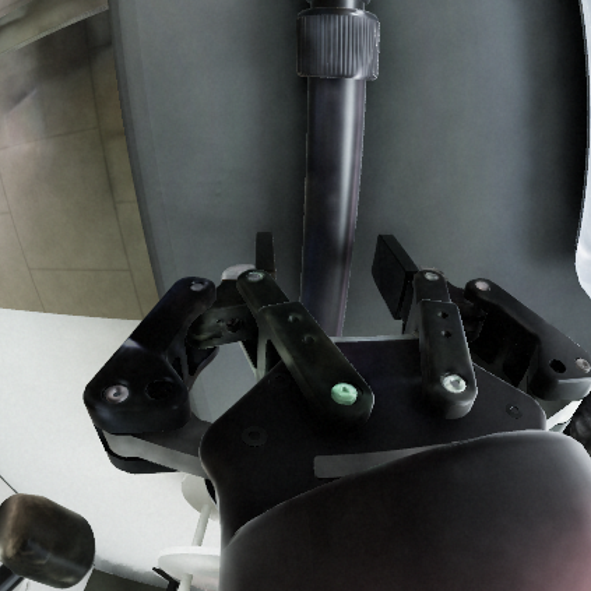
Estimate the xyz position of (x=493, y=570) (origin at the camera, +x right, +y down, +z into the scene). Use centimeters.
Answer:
(2.1, 2.9, 2.8)

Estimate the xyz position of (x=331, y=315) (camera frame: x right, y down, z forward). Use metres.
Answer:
(0.018, 0.009, 0.183)

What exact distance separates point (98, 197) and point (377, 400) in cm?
73.6

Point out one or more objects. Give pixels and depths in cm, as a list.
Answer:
- black rod [330,187]: 14.8 cm

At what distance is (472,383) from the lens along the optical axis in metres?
0.08

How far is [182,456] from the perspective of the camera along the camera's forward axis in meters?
0.07

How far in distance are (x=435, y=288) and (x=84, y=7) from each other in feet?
2.01

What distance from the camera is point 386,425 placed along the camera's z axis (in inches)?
3.01

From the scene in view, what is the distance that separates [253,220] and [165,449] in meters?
0.13

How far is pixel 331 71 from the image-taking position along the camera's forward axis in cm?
11.9

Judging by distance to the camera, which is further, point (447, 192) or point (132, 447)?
point (447, 192)

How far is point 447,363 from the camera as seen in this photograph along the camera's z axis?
0.272 ft

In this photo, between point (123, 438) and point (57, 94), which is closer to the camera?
point (123, 438)

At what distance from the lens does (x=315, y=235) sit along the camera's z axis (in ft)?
0.53

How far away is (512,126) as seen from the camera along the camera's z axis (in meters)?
0.16

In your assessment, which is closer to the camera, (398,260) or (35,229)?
(398,260)

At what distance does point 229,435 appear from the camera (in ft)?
0.24

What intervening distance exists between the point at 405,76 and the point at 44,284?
93.0cm
